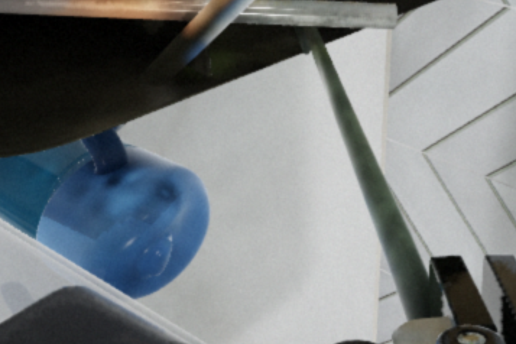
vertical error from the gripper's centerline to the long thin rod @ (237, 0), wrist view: Up 64 mm.
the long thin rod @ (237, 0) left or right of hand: Left.
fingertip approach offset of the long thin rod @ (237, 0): 60 mm.
